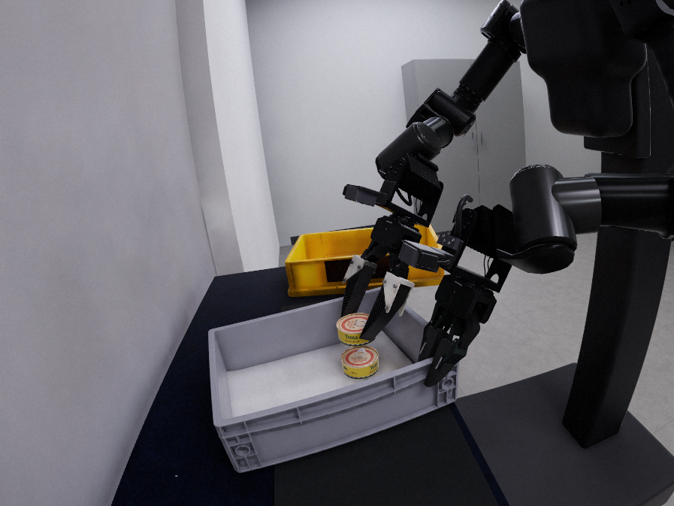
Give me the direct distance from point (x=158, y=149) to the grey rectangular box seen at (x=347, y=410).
93.7 centimetres

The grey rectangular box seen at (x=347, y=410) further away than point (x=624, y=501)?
nope

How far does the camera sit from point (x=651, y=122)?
58.6 centimetres

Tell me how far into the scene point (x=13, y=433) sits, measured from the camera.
32.8 centimetres

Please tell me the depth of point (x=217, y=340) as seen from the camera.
73.9 centimetres

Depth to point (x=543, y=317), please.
211.3 centimetres

